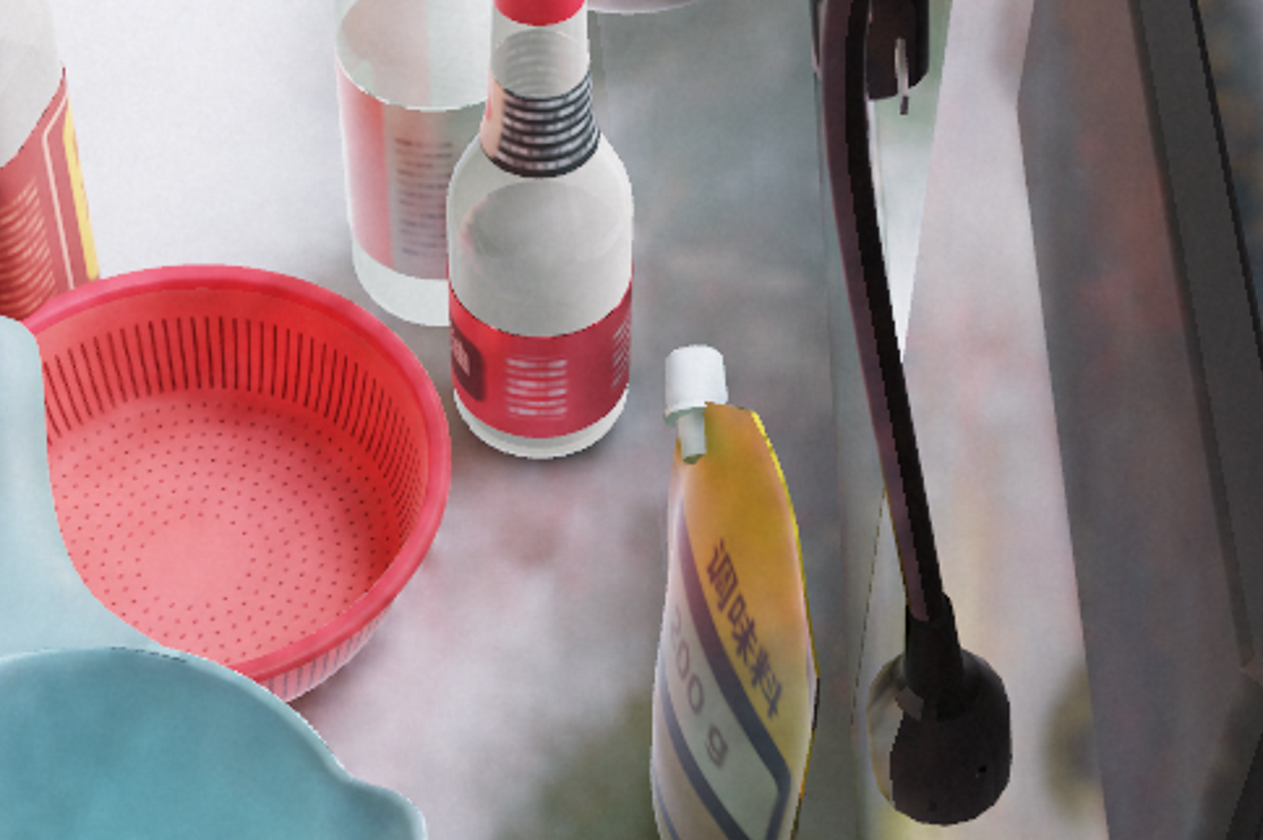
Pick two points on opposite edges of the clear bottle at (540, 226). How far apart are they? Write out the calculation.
Actual size ≈ 6.0 cm
Endpoints: (446, 226), (631, 226)
Size in the image = 631 - 446 = 185 px
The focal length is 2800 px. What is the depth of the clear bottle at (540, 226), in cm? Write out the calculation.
Distance = focal length * actual size / size in the image = 2800 * 6.0 / 185 = 90.8 cm
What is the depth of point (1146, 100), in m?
0.37
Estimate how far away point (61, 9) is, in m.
1.12
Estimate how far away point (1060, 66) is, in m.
0.44
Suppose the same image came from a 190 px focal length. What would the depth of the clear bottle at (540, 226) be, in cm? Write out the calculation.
Distance = focal length * actual size / size in the image = 190 * 6.0 / 185 = 6.2 cm
